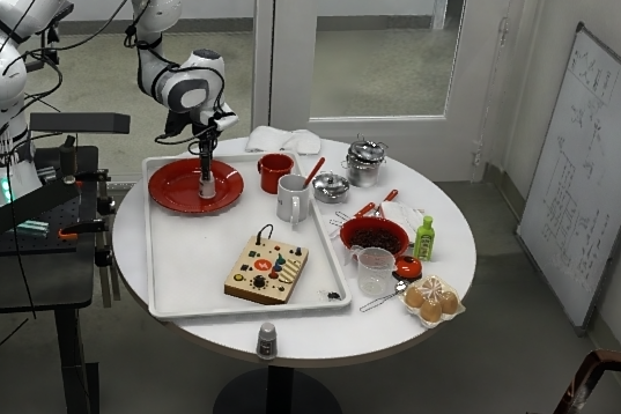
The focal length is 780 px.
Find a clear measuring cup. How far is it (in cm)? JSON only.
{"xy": [377, 273], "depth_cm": 172.8}
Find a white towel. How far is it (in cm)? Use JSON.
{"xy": [266, 137], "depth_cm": 234.6}
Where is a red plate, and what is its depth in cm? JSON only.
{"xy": [176, 185], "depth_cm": 214.7}
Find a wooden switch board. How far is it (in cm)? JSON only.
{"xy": [270, 272], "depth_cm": 179.7}
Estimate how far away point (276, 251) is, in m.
1.86
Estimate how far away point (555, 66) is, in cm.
290.8
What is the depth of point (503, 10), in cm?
305.1
